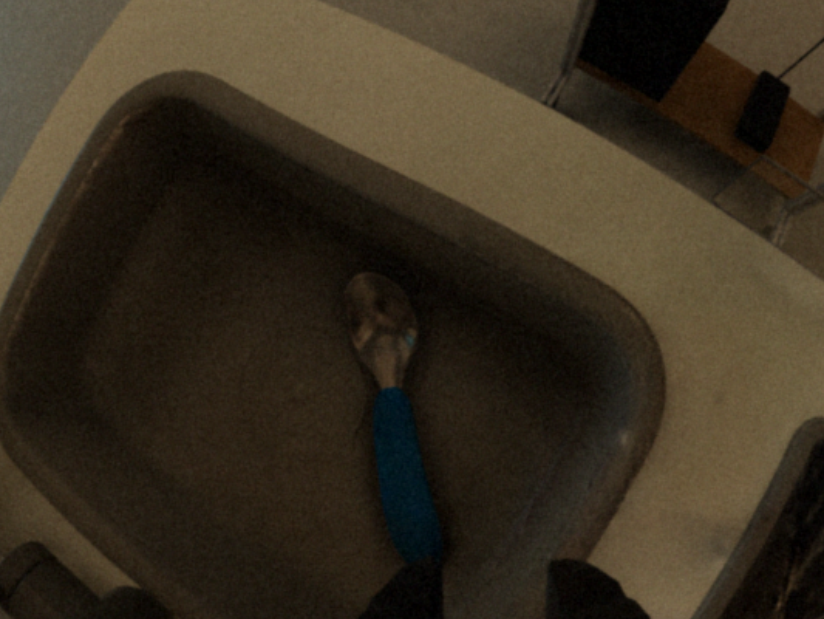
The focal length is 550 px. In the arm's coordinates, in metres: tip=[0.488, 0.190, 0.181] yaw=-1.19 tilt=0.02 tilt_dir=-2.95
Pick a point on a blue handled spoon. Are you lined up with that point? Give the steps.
Blue handled spoon: pixel (391, 341)
Spot straight below the gripper: (483, 513)
Gap right in the image ≈ -0.040 m
Gap up in the image ≈ 0.077 m
Image right, in the arm's axes = (cos(yaw), sin(yaw)) = (cos(-1.19), sin(-1.19)) = (0.372, -0.928)
Image up, in the arm's axes = (-sin(yaw), cos(yaw)) = (0.928, 0.372)
Move = gap right × image right + gap up × image up = -0.040 × (0.372, -0.928) + 0.077 × (0.928, 0.372) = (0.057, 0.066) m
New position = tip + move = (0.488, 0.190) + (0.057, 0.066) = (0.545, 0.256) m
Distance to move = √(0.057² + 0.066²) = 0.087 m
Lined up (within 0.02 m)? 0.087 ≥ 0.02, so no
